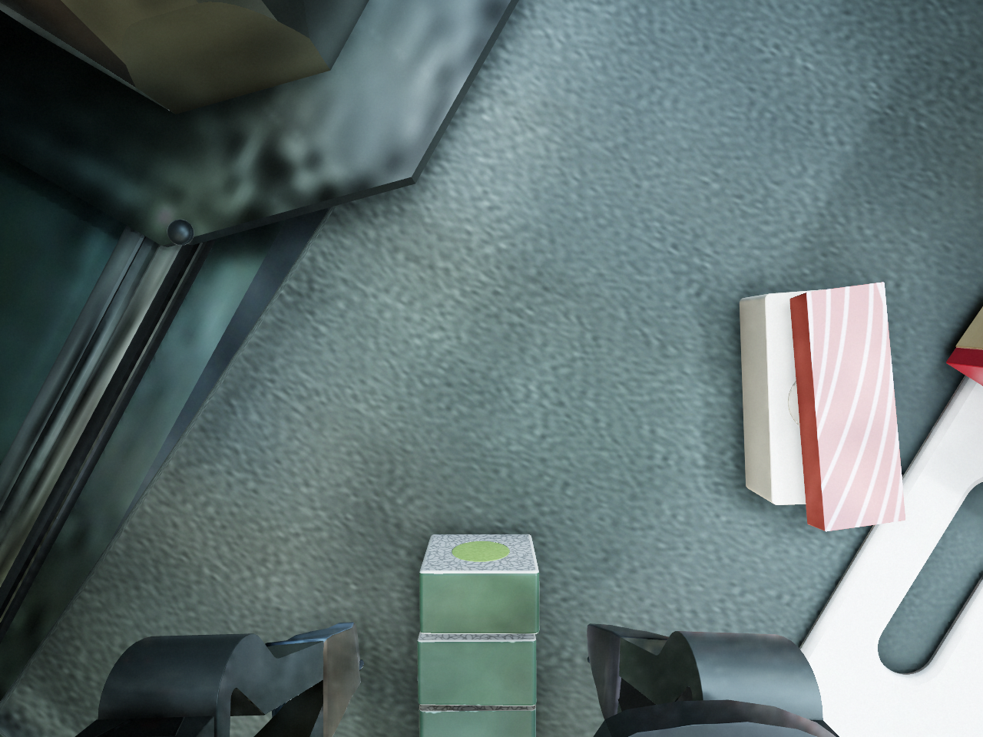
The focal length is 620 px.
What forward distance along the gripper's axis separates the fingertips from the white sushi rice block at x=760, y=316 (centimeters)? Answer in JSON.

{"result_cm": 1.6}

how far from point x=837, y=203 are the gripper tips right now
Answer in centimeters. Answer in JSON.

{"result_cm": 19.4}

Relative to my fingertips, how far to the side is the white sushi rice block at x=760, y=316 (centimeters)? Answer in JSON. Use signs: + is right.

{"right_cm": 9.3}

Between point x=49, y=477 and point x=502, y=305, which sits closer to the tool tip? Answer in JSON.

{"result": "point x=502, y=305"}

